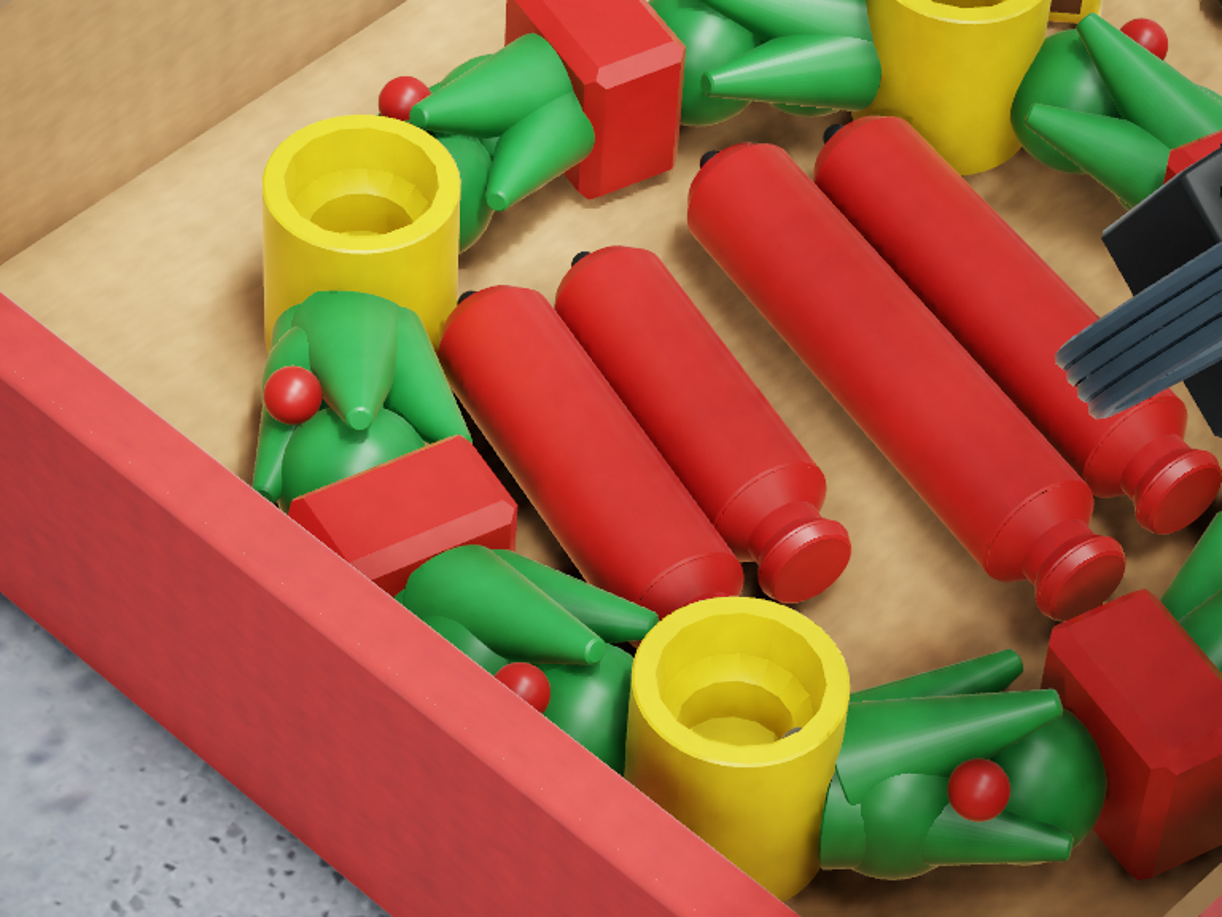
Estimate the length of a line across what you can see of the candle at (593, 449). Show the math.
True size ≈ 1.6 cm
Endpoints: (528, 497), (634, 420)
Apparent size = √((634 - 528)² + (497 - 420)²) = 131 px
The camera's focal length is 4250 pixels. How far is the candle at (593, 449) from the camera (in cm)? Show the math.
Distance = focal length · true size / apparent size = 4250 · 1.6 / 131 = 51.9 cm
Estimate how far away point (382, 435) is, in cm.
49.8
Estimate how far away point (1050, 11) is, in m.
0.58
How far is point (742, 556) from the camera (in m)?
0.51
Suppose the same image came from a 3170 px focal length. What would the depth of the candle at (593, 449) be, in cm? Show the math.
Distance = focal length · true size / apparent size = 3170 · 1.6 / 131 = 38.7 cm
